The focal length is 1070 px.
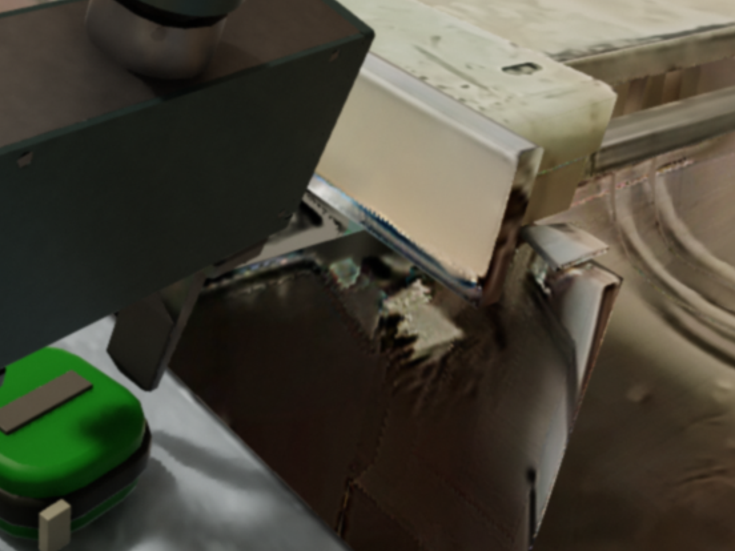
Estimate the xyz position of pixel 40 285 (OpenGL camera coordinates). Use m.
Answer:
(-0.085, -0.003, -0.275)

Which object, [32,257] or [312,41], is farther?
[312,41]

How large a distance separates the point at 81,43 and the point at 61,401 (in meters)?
0.163

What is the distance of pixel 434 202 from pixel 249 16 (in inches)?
10.30

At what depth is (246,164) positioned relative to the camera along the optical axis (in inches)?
12.61

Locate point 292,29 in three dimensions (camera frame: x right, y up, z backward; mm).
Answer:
(-22, 71, -310)

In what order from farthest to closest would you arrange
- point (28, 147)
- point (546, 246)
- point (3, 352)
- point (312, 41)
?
point (546, 246) → point (312, 41) → point (3, 352) → point (28, 147)

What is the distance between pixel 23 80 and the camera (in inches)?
9.74

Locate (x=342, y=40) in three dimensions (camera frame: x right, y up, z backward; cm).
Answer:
(-0.7, 6.9, -31.7)

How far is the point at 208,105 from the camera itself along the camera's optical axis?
28.0 cm

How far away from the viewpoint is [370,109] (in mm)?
574

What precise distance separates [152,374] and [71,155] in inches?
6.63

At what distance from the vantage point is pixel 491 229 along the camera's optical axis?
53.1 centimetres

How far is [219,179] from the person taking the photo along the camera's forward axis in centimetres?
31.3

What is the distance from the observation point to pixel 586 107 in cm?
70.3

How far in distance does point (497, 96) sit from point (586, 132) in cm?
7.5

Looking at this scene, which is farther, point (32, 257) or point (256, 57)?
point (256, 57)

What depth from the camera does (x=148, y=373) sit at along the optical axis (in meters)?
0.403

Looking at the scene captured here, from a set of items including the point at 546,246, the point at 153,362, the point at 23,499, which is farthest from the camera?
the point at 546,246

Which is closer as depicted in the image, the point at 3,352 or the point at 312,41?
the point at 3,352

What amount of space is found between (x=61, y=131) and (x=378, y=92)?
1.117ft

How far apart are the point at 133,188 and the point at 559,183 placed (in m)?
0.507

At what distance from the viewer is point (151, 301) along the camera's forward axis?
0.387 meters
